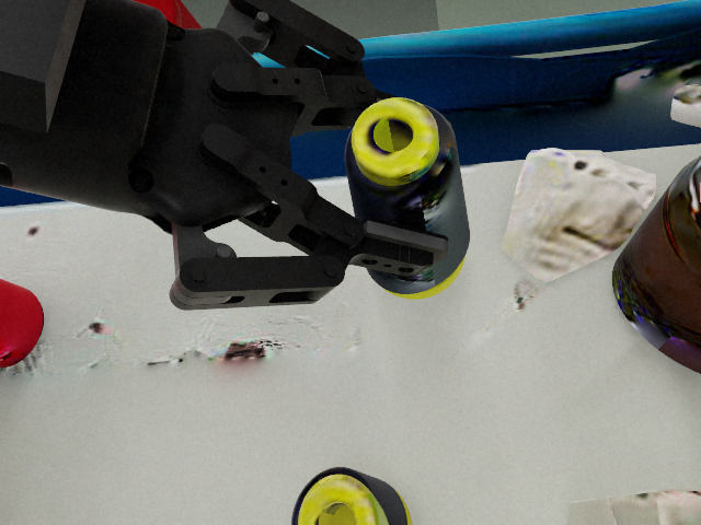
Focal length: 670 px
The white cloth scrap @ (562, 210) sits 0.39 meters from the camera.
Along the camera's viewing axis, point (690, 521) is 0.18 meters out.
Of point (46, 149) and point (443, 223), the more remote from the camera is point (443, 223).
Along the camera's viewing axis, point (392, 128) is 0.26 meters out.
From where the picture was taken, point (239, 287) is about 0.23 meters away.
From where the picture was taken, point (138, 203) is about 0.23 meters away.
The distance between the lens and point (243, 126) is 0.25 meters.
